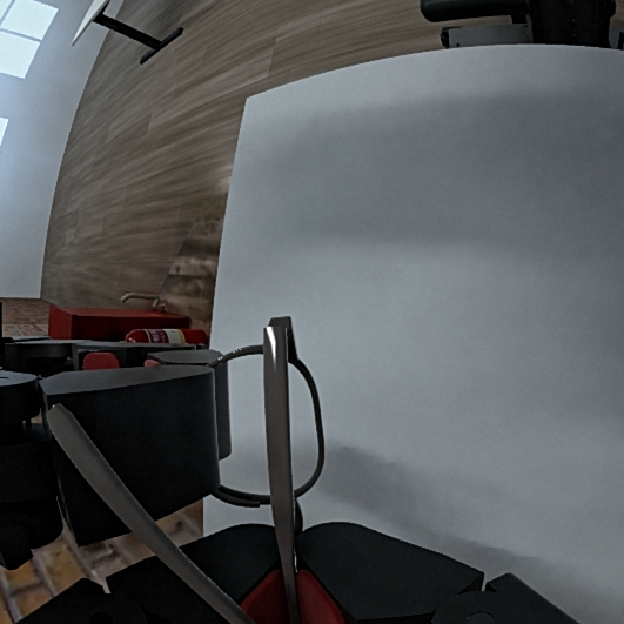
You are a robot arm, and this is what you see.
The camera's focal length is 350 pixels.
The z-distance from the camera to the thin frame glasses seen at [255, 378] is 11.4 cm.
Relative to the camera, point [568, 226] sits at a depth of 20.1 cm.
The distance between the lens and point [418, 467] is 25.7 cm.
